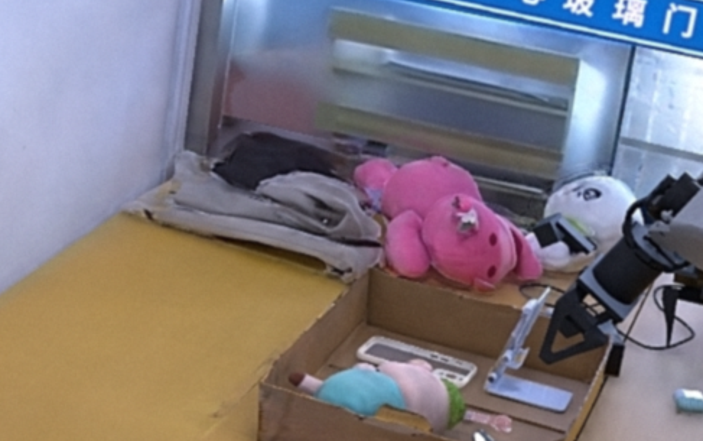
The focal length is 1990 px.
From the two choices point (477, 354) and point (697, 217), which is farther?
point (477, 354)

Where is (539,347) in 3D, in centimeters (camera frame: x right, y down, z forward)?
(25.2, 17.1, 269.2)

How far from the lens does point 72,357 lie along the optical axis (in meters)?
2.534

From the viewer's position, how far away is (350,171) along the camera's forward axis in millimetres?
3219

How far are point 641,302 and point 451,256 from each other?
318 millimetres

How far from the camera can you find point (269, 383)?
2.362 metres

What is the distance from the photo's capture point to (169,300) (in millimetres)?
2768

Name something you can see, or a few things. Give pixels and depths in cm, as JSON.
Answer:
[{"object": "pink plush toy", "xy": [436, 206], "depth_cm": 299.3}, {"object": "phone stand", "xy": [514, 391], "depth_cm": 260.7}]

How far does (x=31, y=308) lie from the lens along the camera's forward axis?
2.663m

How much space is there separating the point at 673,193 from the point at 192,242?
1083 mm

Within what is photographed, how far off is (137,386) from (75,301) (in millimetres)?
271

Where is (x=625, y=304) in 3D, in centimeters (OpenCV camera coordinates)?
(29.4, 8.9, 214.6)

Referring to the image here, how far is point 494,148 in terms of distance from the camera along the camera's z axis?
3.261 metres

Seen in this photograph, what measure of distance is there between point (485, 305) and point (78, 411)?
1.990 feet

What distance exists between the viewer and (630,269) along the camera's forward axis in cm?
212.2

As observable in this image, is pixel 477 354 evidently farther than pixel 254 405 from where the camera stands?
Yes

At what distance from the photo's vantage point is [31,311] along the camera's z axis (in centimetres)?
265.3
